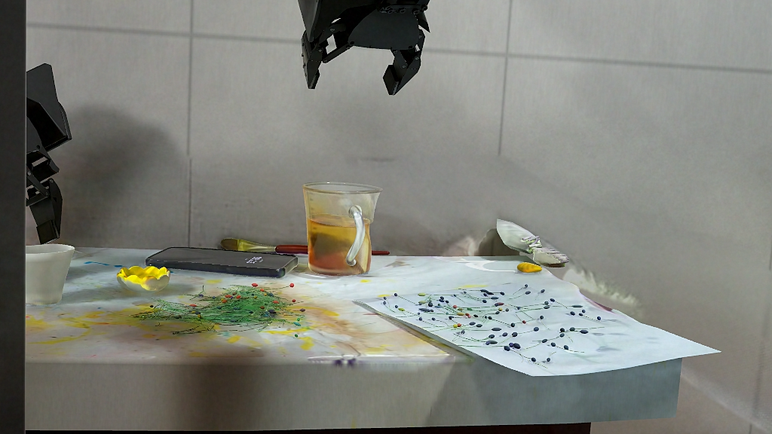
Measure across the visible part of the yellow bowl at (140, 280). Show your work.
True size ≈ 5.1 cm
Edge pixels: (117, 279), (169, 279)
Size in the image = 169 - 117 = 52 px
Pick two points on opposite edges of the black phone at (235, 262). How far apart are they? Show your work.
True size ≈ 16.9 cm
Edge pixels: (150, 255), (294, 267)
Size in the image = sqrt((294 - 150)^2 + (267 - 255)^2) = 144 px
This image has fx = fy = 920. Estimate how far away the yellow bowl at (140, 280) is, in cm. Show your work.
Distance from the camera = focal length * true size / size in the image = 920 * 5.1 / 52 = 90.2 cm
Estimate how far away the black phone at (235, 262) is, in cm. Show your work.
Distance from the camera = focal length * true size / size in the image = 920 * 16.9 / 144 = 108.0 cm
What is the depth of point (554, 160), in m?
1.215
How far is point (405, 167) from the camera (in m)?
1.190
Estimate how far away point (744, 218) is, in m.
1.265
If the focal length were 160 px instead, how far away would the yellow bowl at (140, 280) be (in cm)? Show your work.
Distance from the camera = focal length * true size / size in the image = 160 * 5.1 / 52 = 15.7 cm
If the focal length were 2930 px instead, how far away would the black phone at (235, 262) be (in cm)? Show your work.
Distance from the camera = focal length * true size / size in the image = 2930 * 16.9 / 144 = 343.9 cm
